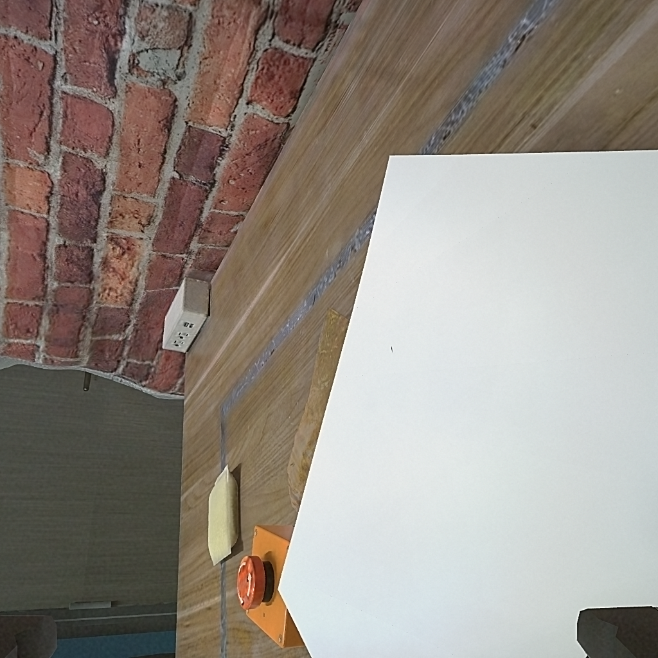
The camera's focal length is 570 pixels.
How far does the white box located at 178,320 lie from the point of view of this shot? Tell me briefly. Answer: About 37.9 inches.
Please report the distance between the lens and the surface at 651,135. Answer in a sentence. Answer: The surface at 651,135 sits about 10.8 inches away.
is the surface at 225,559 behind the surface at 130,317 depth-wise Answer: Nope.
In this image, which is closer: the surface at 331,71 or the surface at 180,299? Tell me briefly. Answer: Closer: the surface at 331,71
distance camera the surface at 450,459
Answer in a sentence. Answer: I'd say 9.4 inches.
Please report the distance between the lens and the surface at 556,106. Tell me briefly. Answer: Roughly 13.1 inches.
What's the spatial distance between the surface at 180,299 and the white box located at 178,320? Tell me briefly. Answer: About 1.5 inches.
